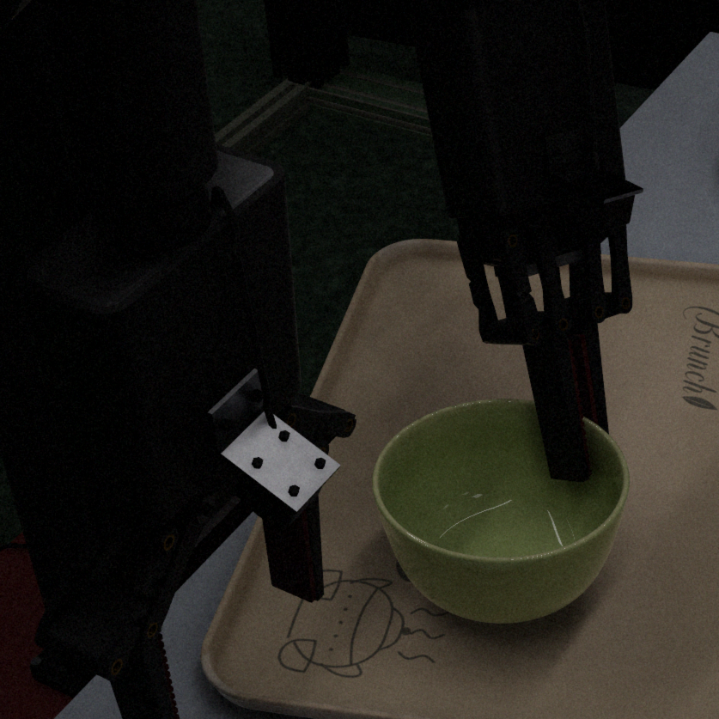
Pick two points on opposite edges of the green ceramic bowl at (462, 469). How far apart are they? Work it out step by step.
Actual size ≈ 12.1 cm
Edges: (373, 469), (612, 545)
Size in pixels = sqrt((612 - 373)^2 + (545 - 469)^2) = 251 px
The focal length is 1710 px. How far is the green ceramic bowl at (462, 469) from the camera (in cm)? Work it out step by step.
Distance = focal length * actual size / size in pixels = 1710 * 12.1 / 251 = 82.4 cm
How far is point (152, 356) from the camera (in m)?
0.539
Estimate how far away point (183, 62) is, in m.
0.503
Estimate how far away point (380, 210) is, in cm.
222.3
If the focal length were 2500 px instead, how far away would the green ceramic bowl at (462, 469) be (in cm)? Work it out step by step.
Distance = focal length * actual size / size in pixels = 2500 * 12.1 / 251 = 120.5 cm
